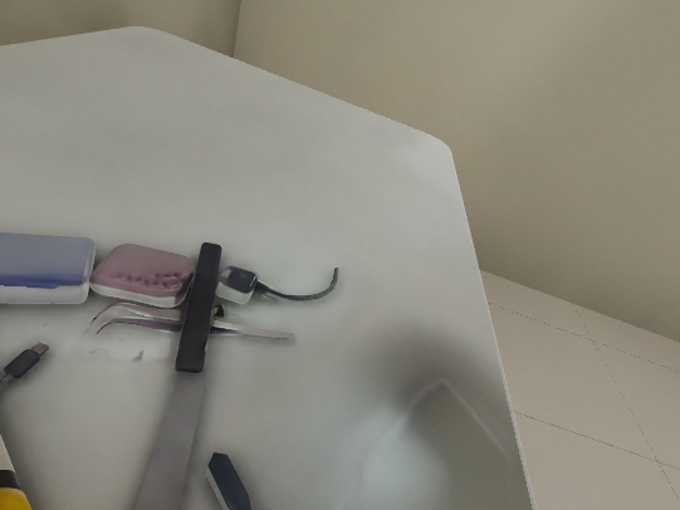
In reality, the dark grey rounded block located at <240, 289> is 2.4cm wide.
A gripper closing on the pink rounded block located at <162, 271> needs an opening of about 5.8cm.
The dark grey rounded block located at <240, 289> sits 24.7cm from the camera.
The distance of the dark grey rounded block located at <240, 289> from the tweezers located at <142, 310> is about 6.2cm.
